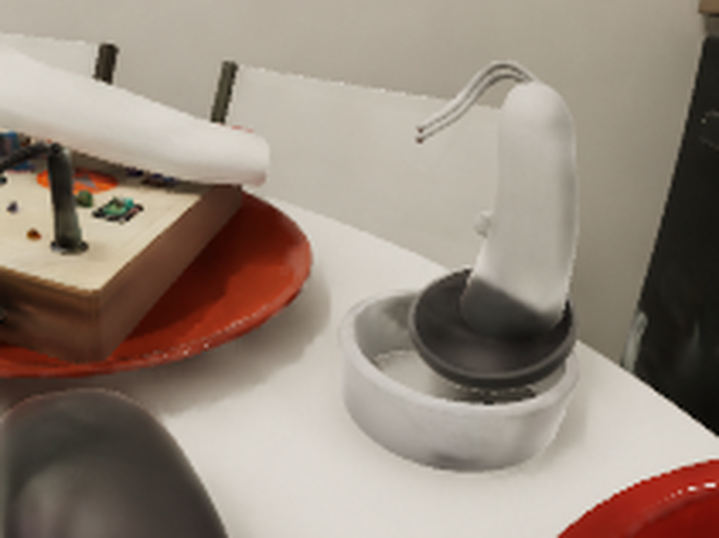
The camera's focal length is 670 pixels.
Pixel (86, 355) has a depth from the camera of 21.1 cm.
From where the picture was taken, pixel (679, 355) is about 74.3 cm away.
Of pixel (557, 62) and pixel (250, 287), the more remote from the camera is pixel (557, 62).
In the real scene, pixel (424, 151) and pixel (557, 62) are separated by 26.0 cm, point to point.
